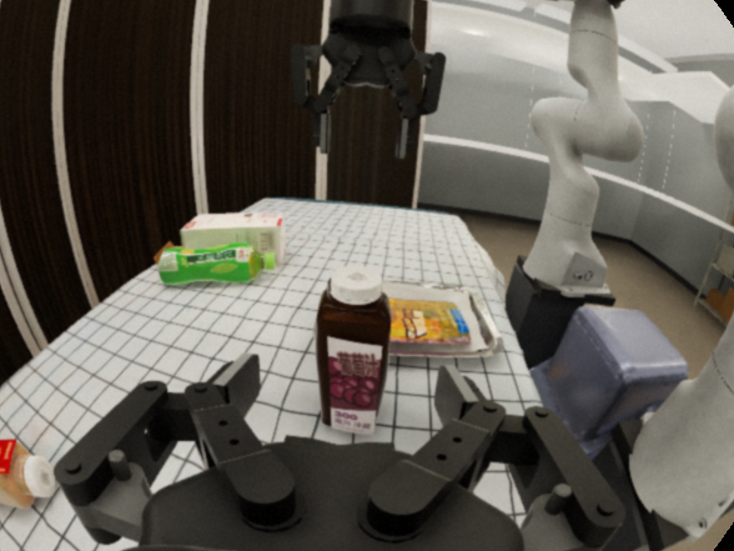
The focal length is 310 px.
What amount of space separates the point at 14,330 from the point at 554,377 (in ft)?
3.72

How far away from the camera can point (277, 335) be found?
40.5 cm

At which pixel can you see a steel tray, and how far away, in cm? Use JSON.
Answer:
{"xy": [493, 340], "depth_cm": 39.6}

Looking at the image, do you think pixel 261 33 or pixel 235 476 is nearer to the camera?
pixel 235 476

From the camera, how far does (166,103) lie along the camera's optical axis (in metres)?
0.77

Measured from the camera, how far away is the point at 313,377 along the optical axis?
1.121 feet

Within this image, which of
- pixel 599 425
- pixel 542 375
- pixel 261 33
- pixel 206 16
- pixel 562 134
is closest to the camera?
pixel 599 425

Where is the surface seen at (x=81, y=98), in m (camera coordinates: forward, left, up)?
(0.580, 0.921, 0.580)

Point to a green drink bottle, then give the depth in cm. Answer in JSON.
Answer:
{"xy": [200, 266], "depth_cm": 48.4}

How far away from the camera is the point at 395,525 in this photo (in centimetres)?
4.4

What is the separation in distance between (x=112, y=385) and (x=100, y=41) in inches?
42.53

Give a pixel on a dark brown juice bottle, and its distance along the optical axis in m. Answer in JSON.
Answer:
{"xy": [353, 392], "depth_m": 0.251}

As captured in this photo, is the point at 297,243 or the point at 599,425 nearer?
the point at 599,425

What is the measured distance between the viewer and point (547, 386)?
525 mm

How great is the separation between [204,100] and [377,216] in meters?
0.73

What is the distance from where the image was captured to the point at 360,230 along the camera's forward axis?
2.666 ft

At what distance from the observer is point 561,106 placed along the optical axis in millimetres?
462

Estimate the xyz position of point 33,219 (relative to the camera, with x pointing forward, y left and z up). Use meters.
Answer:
(0.448, 0.847, 0.144)

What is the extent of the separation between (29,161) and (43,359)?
0.59m

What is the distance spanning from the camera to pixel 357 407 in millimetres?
259
